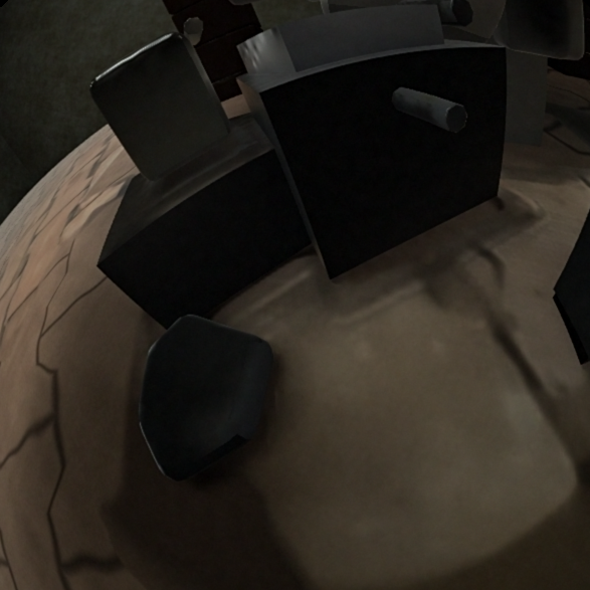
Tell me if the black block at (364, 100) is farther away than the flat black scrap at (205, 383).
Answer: no
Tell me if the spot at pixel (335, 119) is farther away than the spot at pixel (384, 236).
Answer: no
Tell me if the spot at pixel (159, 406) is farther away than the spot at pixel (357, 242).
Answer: no
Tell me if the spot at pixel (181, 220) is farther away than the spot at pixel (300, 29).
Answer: yes
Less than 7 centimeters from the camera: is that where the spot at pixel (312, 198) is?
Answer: no
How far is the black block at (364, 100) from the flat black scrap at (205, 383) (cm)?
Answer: 12.9
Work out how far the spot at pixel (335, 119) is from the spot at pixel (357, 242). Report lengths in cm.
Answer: 6.3
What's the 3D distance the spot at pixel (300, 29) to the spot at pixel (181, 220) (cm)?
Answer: 9.6
